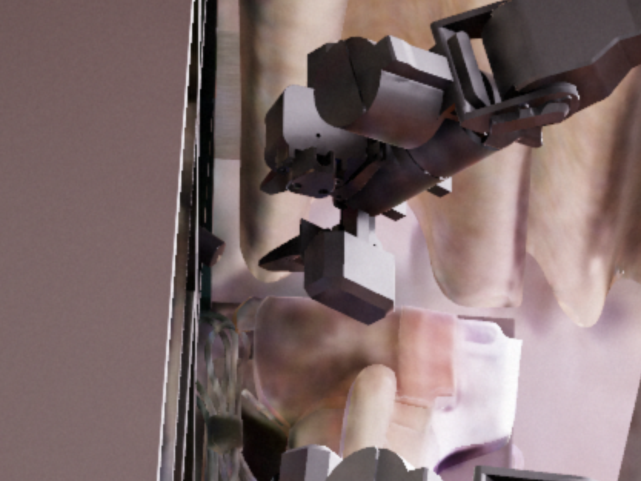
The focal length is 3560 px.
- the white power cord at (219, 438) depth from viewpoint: 2.9 metres
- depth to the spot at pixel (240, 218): 2.9 metres
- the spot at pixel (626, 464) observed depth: 2.8 metres
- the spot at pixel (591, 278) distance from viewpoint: 2.8 metres
